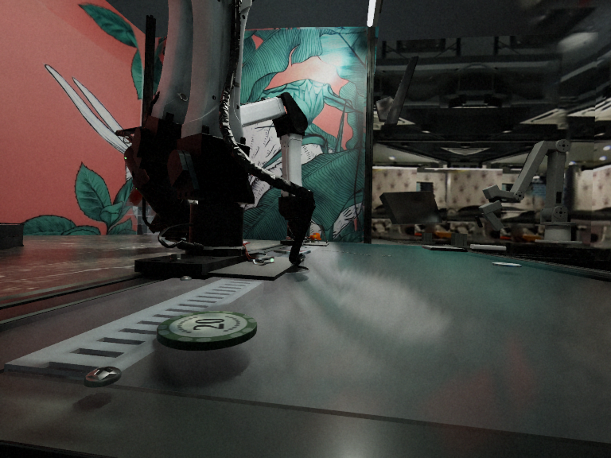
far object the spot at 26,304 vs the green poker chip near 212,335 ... the spot at 26,304
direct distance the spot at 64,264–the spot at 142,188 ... 165 millimeters
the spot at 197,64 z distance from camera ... 350 millimeters
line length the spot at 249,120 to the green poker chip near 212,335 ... 790 millimeters
